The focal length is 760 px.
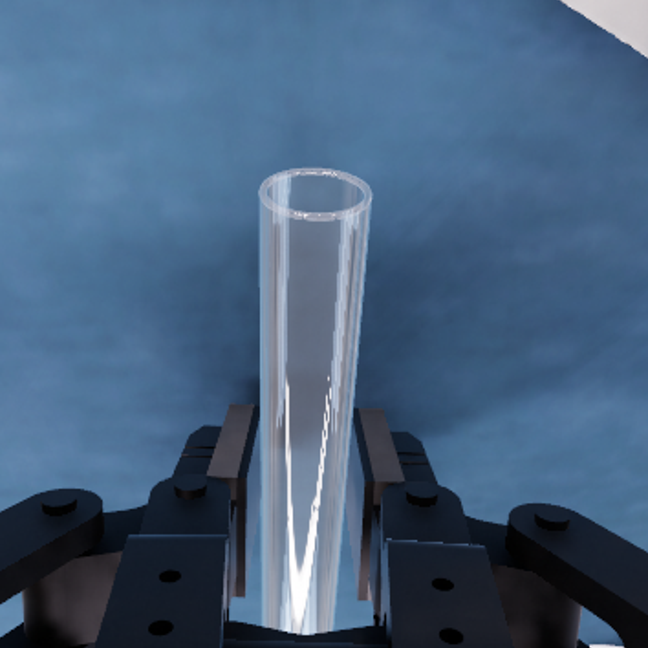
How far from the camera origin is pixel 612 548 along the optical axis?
10.4cm

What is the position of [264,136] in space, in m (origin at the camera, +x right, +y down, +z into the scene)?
(-0.010, -0.032, 0.131)

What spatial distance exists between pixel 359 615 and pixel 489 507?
0.05m

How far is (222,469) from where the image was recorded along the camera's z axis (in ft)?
0.41

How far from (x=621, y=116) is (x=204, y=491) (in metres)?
0.10

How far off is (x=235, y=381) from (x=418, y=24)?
0.08 metres

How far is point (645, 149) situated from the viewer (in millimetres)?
137

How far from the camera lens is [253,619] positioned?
208 millimetres

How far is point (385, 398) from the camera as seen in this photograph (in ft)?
0.55

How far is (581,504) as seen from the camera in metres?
0.19

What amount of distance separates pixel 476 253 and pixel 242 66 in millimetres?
56

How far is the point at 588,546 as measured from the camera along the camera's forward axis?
10.4cm

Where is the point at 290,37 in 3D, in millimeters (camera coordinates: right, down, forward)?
(-6, -46, 122)

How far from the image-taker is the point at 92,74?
0.403 feet

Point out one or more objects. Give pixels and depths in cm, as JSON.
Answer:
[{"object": "glass test tube", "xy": [301, 495], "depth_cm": 15.1}]
